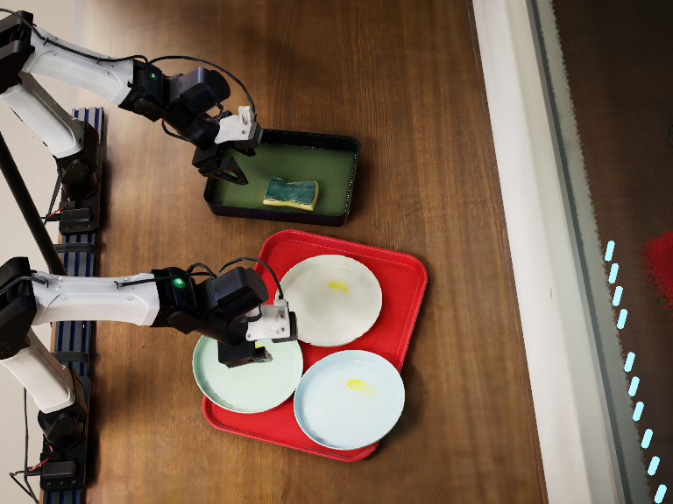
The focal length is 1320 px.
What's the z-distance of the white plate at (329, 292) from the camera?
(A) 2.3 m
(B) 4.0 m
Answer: (A)
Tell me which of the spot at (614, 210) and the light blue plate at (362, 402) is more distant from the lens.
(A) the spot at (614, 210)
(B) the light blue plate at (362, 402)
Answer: (B)
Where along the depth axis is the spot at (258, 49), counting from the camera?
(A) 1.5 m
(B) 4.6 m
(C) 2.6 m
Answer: (C)
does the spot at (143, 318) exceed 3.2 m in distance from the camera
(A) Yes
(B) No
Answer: (B)
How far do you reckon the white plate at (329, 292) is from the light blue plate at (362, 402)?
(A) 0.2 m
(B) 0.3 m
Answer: (A)
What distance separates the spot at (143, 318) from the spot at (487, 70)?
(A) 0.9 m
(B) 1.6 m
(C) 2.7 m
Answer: (A)
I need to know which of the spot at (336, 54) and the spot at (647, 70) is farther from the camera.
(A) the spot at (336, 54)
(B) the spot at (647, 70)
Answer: (A)
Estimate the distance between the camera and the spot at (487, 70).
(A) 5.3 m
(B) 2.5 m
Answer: (B)
